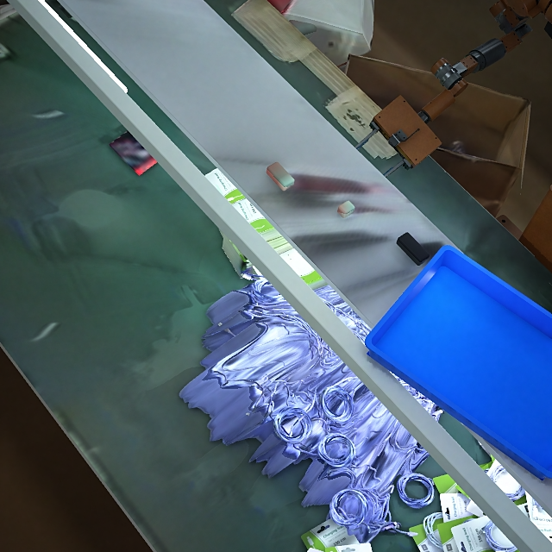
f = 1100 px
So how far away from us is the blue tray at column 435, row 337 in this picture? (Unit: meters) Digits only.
2.12
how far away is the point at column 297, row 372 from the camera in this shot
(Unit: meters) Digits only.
2.46
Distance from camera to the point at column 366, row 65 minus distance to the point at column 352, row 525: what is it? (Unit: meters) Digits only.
1.19
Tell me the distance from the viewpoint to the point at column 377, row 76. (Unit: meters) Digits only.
3.53
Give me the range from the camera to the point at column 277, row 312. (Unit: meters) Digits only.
2.49
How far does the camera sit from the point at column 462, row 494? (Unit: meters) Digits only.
2.40
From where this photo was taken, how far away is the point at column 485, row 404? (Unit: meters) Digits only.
2.06
